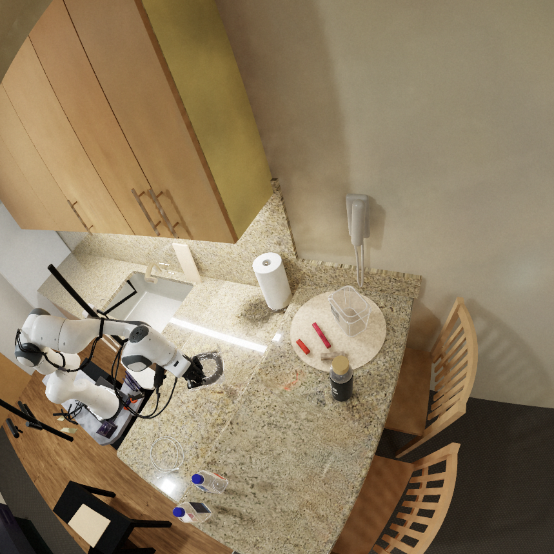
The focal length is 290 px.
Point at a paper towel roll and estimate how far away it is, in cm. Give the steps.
Position in the image: (274, 289)
Edge pixels: (263, 253), (282, 308)
Apparent size = sqrt((282 - 263)^2 + (308 - 253)^2) = 58 px
Real size ≈ 27.6 cm
Depth = focal length * real size / apparent size = 290 * 27.6 / 58 = 138.0 cm
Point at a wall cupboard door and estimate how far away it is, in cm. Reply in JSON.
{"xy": [116, 153], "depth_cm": 78.0}
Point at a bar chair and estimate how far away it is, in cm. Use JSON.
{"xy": [413, 394], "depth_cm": 108.8}
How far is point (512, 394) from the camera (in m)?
1.197
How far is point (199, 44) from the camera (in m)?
0.563
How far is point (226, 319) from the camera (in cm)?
143.8
